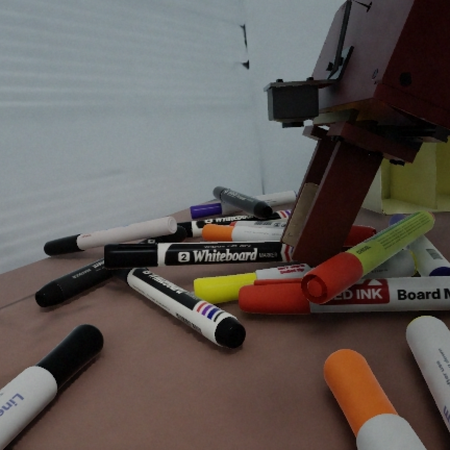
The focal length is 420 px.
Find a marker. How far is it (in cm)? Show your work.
Location: (359, 297)
Edge pixels: (418, 277), (418, 310)
Apparent size = 310 - 277 = 33 px
Physical size ≈ 1.6 cm
Depth = focal length * physical size / apparent size = 420 * 1.6 / 33 = 20.4 cm
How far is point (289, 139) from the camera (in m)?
0.81
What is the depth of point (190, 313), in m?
0.21
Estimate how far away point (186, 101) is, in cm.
66.0
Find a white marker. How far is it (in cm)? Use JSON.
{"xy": [449, 372], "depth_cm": 13.2}
